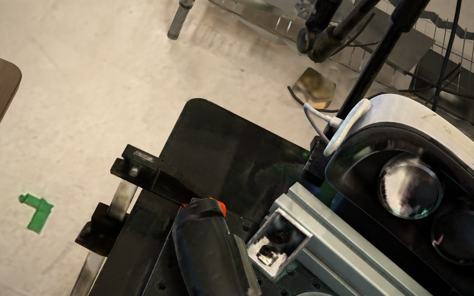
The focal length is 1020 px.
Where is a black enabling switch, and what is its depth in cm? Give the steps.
Pixel: (209, 274)
Endpoints: (178, 263), (243, 241)
Span in pixels = √((243 − 178)² + (263 − 241)²) = 69 px
True span ≈ 5.9 cm
Depth = focal length × true span / span in pixels = 1020 × 5.9 / 69 = 87.2 cm
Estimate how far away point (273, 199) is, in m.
0.98
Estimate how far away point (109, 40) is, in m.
2.15
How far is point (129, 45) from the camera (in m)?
2.16
